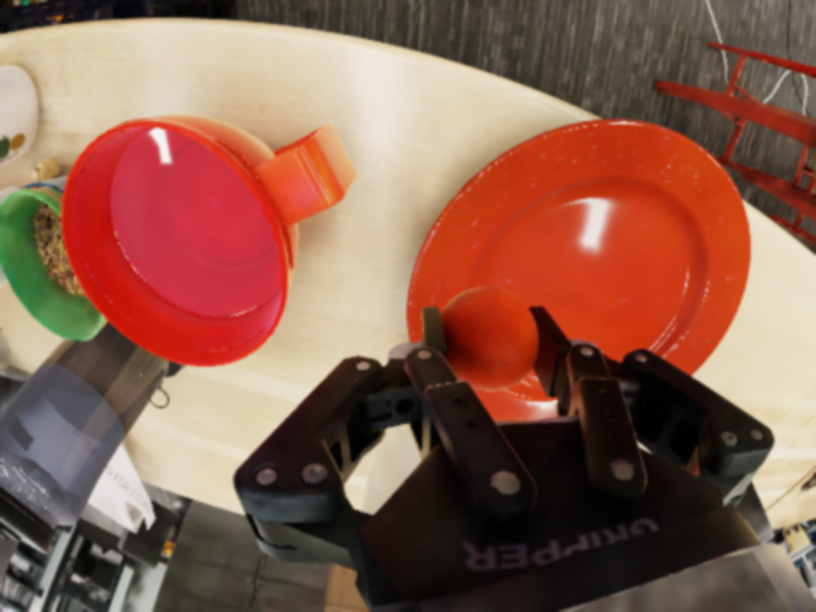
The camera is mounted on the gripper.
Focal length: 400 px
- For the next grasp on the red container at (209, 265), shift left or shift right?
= left
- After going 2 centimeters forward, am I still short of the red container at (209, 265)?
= Yep
